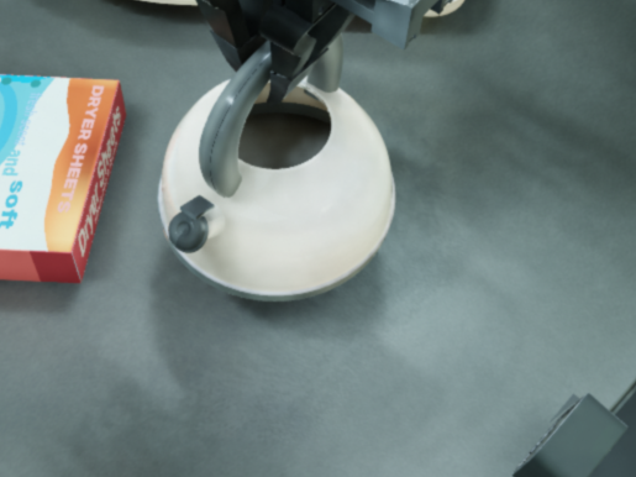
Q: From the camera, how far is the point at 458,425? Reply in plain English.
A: Roughly 594 millimetres from the viewpoint.
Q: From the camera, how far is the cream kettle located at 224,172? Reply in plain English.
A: Roughly 525 millimetres from the viewpoint.
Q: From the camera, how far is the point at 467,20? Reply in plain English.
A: Roughly 746 millimetres from the viewpoint.
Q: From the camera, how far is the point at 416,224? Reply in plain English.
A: Roughly 660 millimetres from the viewpoint.
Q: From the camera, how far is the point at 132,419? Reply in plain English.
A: Roughly 594 millimetres from the viewpoint.
